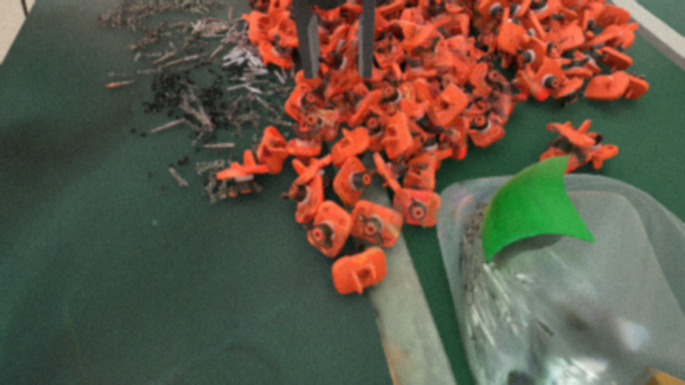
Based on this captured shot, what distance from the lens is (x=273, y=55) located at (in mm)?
389

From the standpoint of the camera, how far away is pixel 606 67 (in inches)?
17.62

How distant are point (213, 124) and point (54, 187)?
0.129m

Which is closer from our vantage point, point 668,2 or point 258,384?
point 258,384

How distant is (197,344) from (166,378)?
0.023 m

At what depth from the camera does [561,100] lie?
40.5 cm

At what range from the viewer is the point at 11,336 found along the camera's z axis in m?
0.228

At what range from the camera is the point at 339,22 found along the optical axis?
1.295 ft

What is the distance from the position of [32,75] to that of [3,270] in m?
0.221

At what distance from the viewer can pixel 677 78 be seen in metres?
0.441

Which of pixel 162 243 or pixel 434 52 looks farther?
pixel 434 52

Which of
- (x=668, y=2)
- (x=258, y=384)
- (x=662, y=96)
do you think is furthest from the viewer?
(x=668, y=2)

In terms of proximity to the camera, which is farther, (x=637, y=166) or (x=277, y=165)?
(x=637, y=166)

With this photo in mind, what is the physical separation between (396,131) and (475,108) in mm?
96

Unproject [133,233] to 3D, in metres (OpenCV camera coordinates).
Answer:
(-0.150, 0.029, 0.273)

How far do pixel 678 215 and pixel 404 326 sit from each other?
0.262 m

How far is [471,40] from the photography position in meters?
0.420

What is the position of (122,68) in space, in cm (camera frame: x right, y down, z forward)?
(-22.3, -12.5, 38.7)

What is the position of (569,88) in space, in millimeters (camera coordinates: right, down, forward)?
(219, -100, 370)

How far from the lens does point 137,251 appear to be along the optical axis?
0.265m

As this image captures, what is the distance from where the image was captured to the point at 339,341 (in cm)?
23.4

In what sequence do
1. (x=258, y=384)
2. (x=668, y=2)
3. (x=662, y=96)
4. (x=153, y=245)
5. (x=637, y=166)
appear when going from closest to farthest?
(x=258, y=384) < (x=153, y=245) < (x=637, y=166) < (x=662, y=96) < (x=668, y=2)

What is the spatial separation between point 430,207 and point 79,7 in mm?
473
